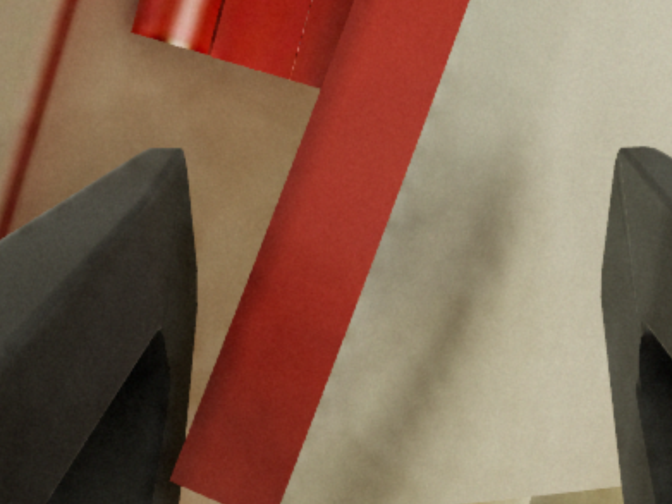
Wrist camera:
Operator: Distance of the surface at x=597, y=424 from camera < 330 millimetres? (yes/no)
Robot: Yes
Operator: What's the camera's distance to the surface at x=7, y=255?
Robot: 7.0 centimetres from the camera.
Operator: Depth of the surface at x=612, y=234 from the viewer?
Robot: Approximately 9.9 centimetres.
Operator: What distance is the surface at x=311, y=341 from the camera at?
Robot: The camera is 8.4 centimetres from the surface at x=311, y=341.
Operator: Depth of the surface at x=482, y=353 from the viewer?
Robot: The depth is 11.1 centimetres.
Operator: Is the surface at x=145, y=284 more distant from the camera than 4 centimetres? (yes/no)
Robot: Yes
